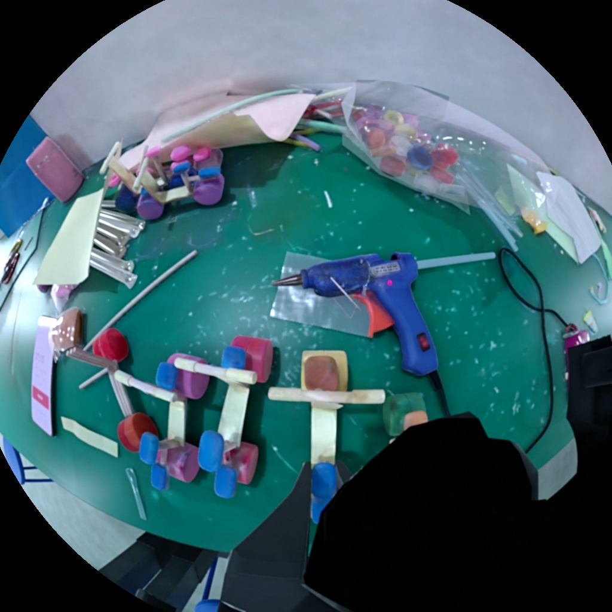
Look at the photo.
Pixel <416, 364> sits 159 millimetres from the camera.
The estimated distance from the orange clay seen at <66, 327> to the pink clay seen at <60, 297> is 63 millimetres.
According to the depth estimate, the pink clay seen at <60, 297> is 181 millimetres from the camera.
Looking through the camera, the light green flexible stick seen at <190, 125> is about 239 millimetres away.
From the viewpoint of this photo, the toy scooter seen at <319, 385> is 121 millimetres away.
